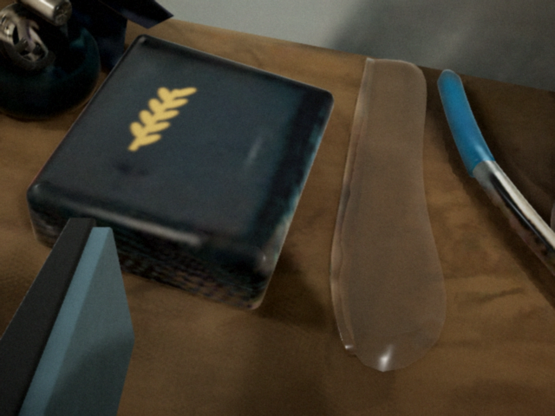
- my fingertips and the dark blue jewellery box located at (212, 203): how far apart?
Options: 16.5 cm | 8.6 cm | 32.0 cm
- 8.6 cm
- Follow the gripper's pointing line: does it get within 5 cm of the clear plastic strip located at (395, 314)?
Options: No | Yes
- No
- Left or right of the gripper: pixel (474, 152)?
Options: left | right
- right
